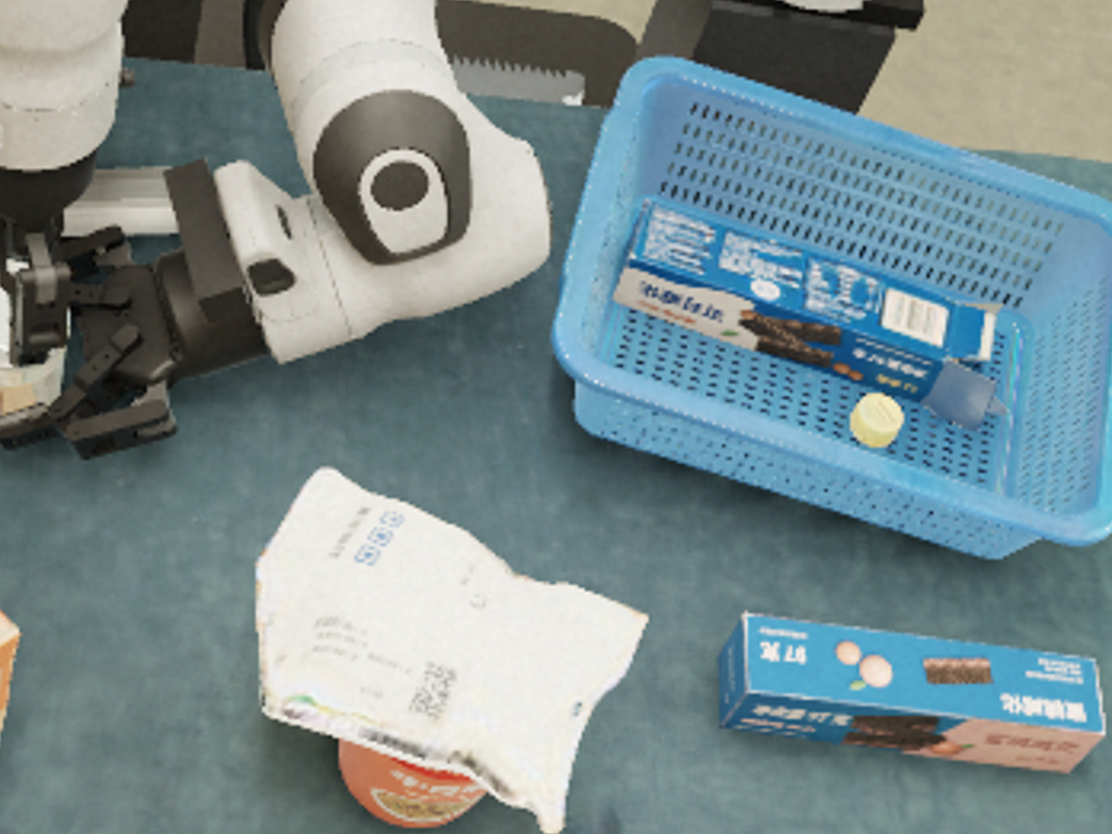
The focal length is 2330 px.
Comparing the blue basket at pixel 1088,295 with the blue cookie box at pixel 774,698, the nearer to the camera is the blue cookie box.
The distance from the camera to the red bucket at pixel 432,806 is 4 ft.
